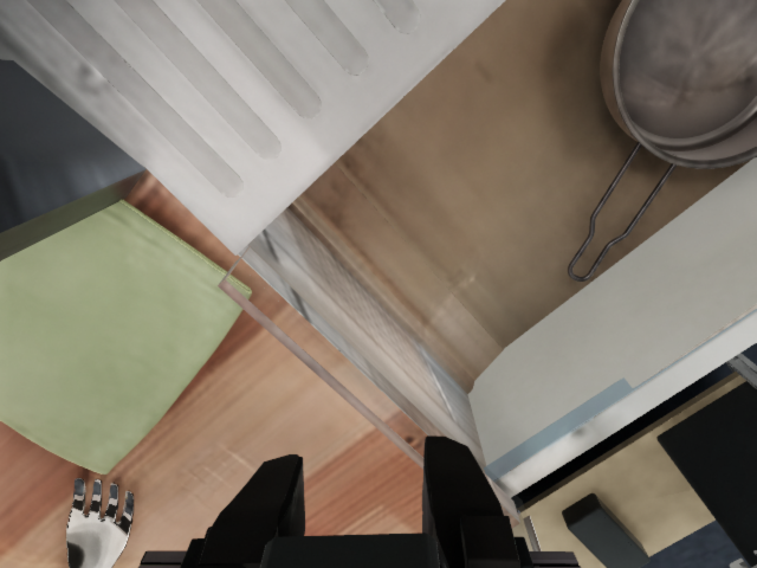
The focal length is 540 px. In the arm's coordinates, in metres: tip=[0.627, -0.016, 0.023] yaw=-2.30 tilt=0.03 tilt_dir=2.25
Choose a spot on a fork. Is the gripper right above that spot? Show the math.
Fork: pixel (88, 548)
Going straight down, the gripper lands at: (367, 385)
Offset right in the picture ≈ -0.118 m
Offset up in the picture ≈ -0.078 m
Picture right, in the arm's axes = (cos(yaw), sin(yaw)) = (cos(-2.30), sin(-2.30)) = (-0.666, -0.746)
Picture up, in the arm's axes = (-sin(yaw), cos(yaw)) = (0.746, -0.666)
Move = offset right · picture right + offset up · picture up = -0.118 · (-0.666, -0.746) + (-0.078) · (0.746, -0.666) = (0.020, 0.140) m
Goal = tip + move = (0.627, -0.016) + (0.020, 0.140) = (0.647, 0.124) m
Distance to move = √(0.020² + 0.140²) = 0.141 m
Lined up (within 0.02 m)? 0.141 ≥ 0.02, so no
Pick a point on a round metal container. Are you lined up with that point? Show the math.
Round metal container: pixel (660, 63)
Going straight down, the gripper lands at: (367, 385)
Offset right in the picture ≈ 0.137 m
Offset up in the picture ≈ 0.116 m
Picture right, in the arm's axes = (cos(yaw), sin(yaw)) = (cos(-2.30), sin(-2.30)) = (-0.666, -0.746)
Picture up, in the arm's axes = (-sin(yaw), cos(yaw)) = (0.746, -0.666)
Move = offset right · picture right + offset up · picture up = 0.137 · (-0.666, -0.746) + 0.116 · (0.746, -0.666) = (-0.005, -0.179) m
Goal = tip + move = (0.627, -0.016) + (-0.005, -0.179) = (0.622, -0.195) m
Distance to move = √((-0.005)² + (-0.179)²) = 0.179 m
Lined up (within 0.02 m)? 0.179 ≥ 0.02, so no
